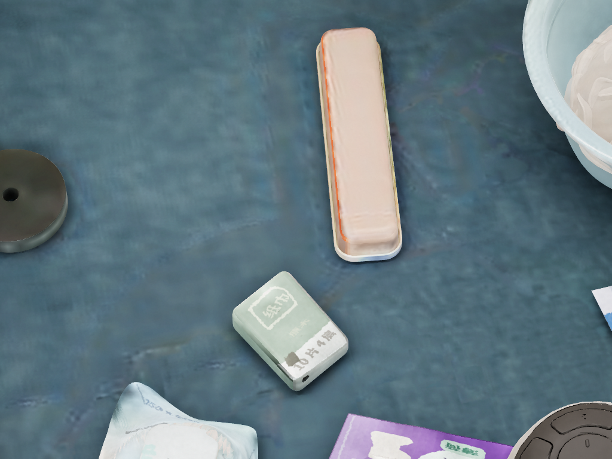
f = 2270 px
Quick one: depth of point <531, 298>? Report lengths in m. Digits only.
1.65
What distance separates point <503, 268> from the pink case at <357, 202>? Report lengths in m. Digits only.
0.12
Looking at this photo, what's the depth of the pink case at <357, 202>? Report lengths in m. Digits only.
1.66
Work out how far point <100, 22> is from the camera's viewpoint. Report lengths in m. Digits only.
1.78
